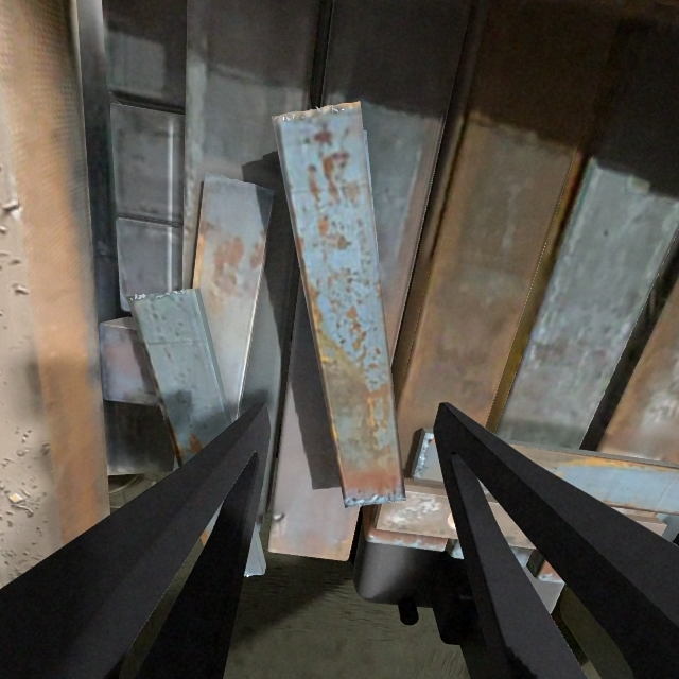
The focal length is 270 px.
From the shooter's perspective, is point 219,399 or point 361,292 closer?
point 361,292

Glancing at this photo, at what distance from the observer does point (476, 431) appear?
0.068 meters

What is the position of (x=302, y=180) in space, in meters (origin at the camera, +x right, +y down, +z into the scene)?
(-0.018, -0.079, 0.133)

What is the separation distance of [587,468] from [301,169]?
0.281 metres

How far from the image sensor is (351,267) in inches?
5.66

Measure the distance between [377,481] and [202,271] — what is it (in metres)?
0.176

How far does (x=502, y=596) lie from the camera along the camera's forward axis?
61 millimetres

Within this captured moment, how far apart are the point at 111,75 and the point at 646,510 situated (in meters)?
0.501

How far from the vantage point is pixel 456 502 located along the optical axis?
7.6cm

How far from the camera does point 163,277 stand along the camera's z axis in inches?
8.23

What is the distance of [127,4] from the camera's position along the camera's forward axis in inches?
6.61

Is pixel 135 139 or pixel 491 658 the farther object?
pixel 135 139

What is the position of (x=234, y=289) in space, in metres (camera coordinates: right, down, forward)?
(-0.066, -0.032, 0.168)

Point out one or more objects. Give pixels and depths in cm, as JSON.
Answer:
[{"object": "weathered flat bar", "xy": [177, 319], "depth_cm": 16.6}, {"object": "rusty metal bar", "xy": [343, 323], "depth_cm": 15.1}]

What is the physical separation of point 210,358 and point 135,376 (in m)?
0.111

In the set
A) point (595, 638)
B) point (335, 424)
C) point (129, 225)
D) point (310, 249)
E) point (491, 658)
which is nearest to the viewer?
point (491, 658)

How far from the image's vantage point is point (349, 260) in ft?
0.469

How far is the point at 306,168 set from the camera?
132mm
